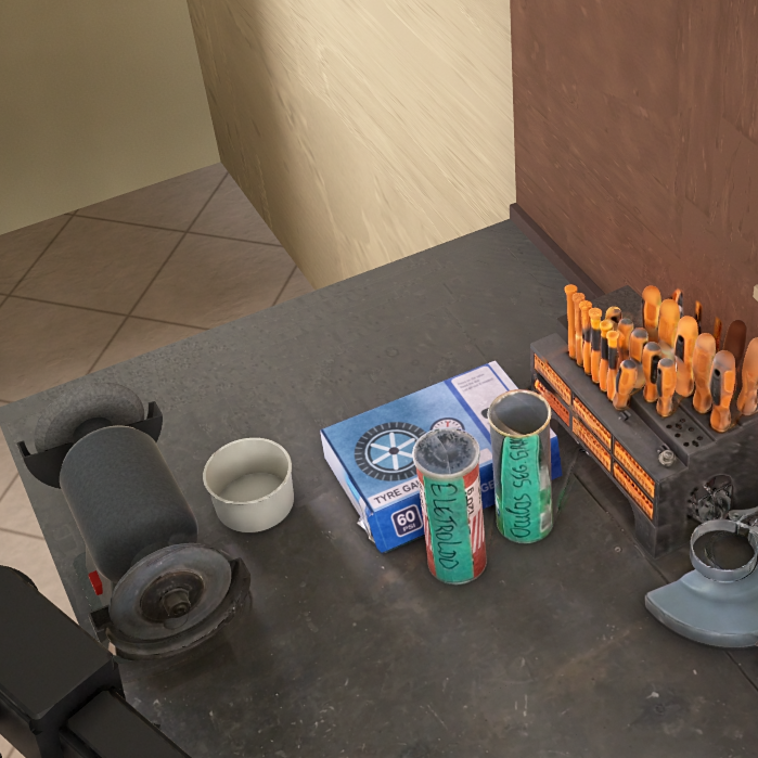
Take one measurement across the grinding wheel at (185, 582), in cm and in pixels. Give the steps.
True size ≈ 12.6 cm
Opposite edges: (111, 620), (228, 561)
Size in pixels = √((228 − 111)² + (620 − 561)²) = 131 px
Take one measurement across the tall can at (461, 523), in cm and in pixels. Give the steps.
True size ≈ 6.5 cm
Opposite edges: (424, 528), (483, 521)
Size in pixels = √((483 − 424)² + (528 − 521)²) = 59 px
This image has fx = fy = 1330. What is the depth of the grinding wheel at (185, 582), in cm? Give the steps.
Distance from the camera = focal length × true size / size in pixels = 1330 × 12.6 / 131 = 127.9 cm
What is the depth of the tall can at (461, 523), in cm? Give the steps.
Distance from the camera = focal length × true size / size in pixels = 1330 × 6.5 / 59 = 146.5 cm
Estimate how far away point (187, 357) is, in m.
1.797
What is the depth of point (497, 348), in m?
1.768
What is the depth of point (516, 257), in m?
1.904
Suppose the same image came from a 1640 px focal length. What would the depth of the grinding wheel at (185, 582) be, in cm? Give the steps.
Distance from the camera = focal length × true size / size in pixels = 1640 × 12.6 / 131 = 157.7 cm
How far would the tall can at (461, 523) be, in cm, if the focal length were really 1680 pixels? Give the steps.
Distance from the camera = focal length × true size / size in pixels = 1680 × 6.5 / 59 = 185.1 cm
